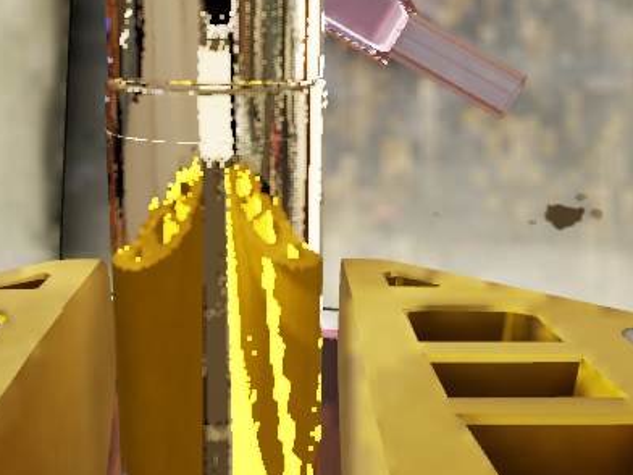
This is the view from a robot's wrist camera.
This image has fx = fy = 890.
- Depth estimate for the point at (209, 176), please. Report lengths in centimeters.
- 7.7 centimeters
- From the camera's point of view, is the point at (126, 123) more than 5 centimeters away? True or false?
- true
- i need the depth for the shiny metallic cylinder at (186, 348)
Report lengths in centimeters.
- 8.1 centimeters
- Along the viewing direction, how far away is the pink lip gloss tube at (372, 23)? Report lengths in centimeters.
- 23.6 centimeters
